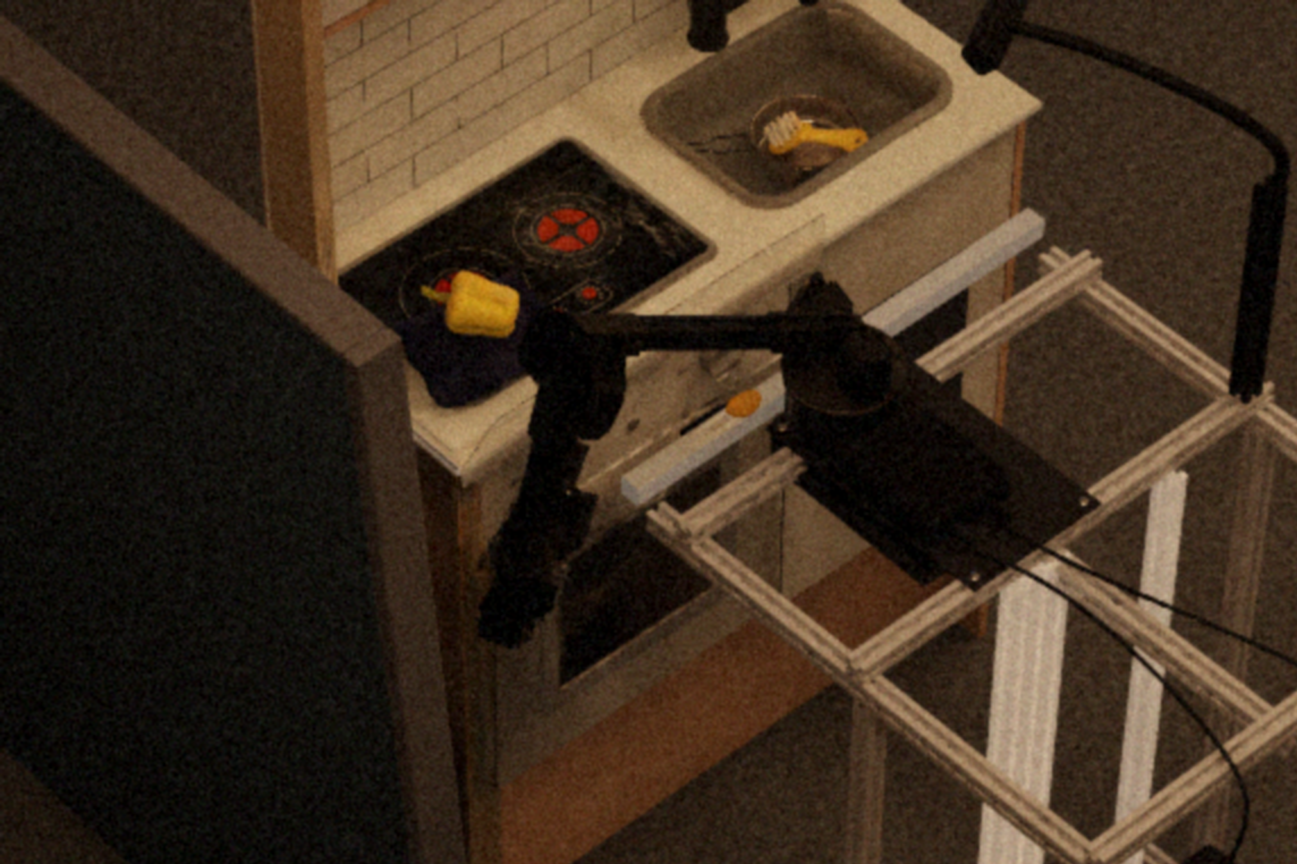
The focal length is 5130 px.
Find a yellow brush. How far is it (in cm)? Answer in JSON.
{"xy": [799, 134], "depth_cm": 443.7}
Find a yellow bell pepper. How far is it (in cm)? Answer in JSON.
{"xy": [495, 300], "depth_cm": 414.8}
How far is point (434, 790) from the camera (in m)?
4.06
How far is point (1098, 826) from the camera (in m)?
4.75
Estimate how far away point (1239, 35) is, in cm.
550.9
